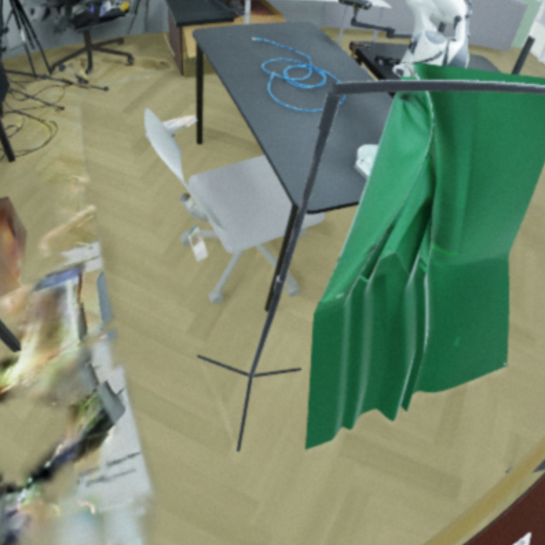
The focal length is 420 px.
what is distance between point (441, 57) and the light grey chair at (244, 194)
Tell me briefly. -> My estimate is 3.0 feet.
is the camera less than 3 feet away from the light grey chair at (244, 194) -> no
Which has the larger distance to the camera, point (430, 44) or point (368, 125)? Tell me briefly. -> Probably point (368, 125).
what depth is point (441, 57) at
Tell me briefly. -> 3.4 feet.
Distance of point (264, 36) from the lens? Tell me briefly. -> That's 6.0 feet.
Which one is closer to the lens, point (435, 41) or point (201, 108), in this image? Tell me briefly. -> Should be point (435, 41).
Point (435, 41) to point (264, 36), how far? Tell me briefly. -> roughly 3.6 feet
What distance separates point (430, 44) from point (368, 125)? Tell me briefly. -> Around 1.7 feet.
